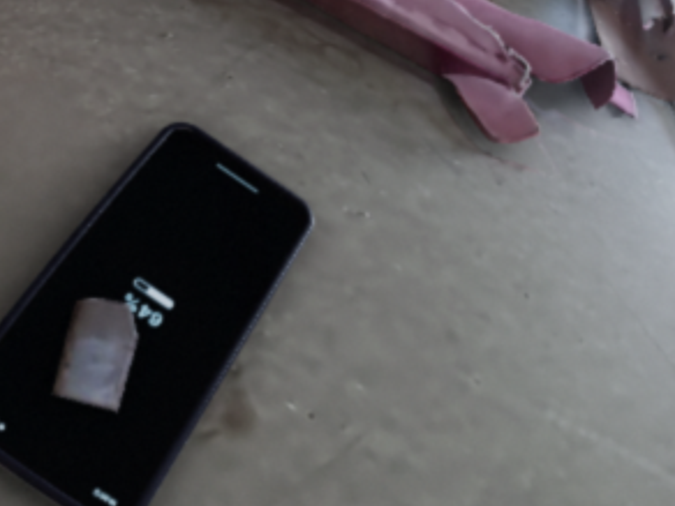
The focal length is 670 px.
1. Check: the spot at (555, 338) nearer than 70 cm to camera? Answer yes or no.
Yes
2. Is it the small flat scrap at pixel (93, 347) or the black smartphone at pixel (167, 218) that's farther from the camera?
The black smartphone
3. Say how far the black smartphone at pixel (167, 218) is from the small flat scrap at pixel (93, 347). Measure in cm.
6.9 cm
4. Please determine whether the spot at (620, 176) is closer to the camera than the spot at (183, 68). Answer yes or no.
No
